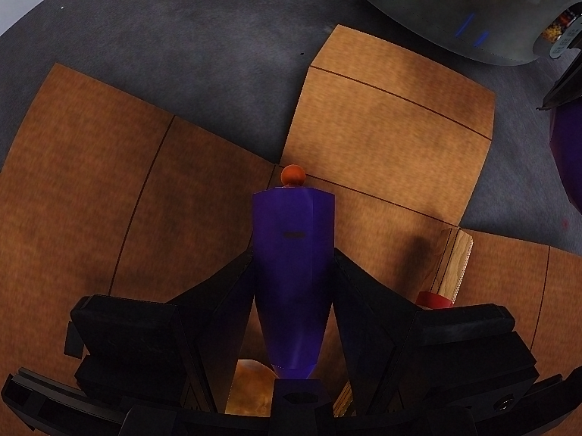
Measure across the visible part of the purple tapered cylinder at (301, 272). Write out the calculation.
Physical size ≈ 3.1 cm
Endpoints: (254, 272), (333, 272)
Size in pixels = 333 - 254 = 79 px
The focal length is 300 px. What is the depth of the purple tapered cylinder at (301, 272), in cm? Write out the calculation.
Distance from the camera = focal length * physical size / size in pixels = 300 * 3.1 / 79 = 11.8 cm
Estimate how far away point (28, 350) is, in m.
0.095
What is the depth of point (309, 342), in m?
0.108
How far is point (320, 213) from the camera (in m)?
0.114
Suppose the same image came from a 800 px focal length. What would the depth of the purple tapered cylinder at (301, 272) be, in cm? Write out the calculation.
Distance from the camera = focal length * physical size / size in pixels = 800 * 3.1 / 79 = 31.4 cm
